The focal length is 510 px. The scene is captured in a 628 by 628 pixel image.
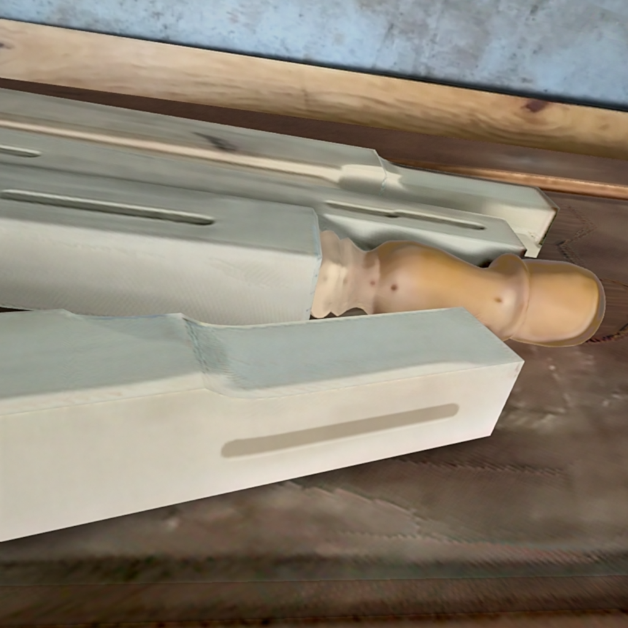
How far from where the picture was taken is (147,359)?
207mm

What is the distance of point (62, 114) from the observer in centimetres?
43.0

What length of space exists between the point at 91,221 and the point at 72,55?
1.110m

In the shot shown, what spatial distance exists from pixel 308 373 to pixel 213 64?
1176mm

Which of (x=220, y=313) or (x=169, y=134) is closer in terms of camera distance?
(x=220, y=313)

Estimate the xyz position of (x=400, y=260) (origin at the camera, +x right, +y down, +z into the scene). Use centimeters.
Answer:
(5.7, -3.5, 33.5)

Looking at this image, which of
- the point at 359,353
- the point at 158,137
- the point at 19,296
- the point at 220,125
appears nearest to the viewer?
the point at 359,353

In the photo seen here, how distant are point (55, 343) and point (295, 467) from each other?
4.76 inches

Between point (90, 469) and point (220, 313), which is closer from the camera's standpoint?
point (90, 469)

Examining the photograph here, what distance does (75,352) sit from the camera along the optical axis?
0.669ft

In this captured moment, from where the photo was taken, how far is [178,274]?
311 millimetres

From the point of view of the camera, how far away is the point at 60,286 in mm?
312

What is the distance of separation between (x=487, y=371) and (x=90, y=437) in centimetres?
18.8

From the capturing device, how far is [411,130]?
1.303 metres

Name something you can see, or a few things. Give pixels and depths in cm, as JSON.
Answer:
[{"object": "pale furniture leg", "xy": [371, 394], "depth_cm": 23.8}]

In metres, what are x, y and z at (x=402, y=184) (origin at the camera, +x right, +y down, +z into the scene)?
(0.080, -0.119, 0.466)

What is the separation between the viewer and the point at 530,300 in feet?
1.132

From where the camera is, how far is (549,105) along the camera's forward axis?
1.330 m
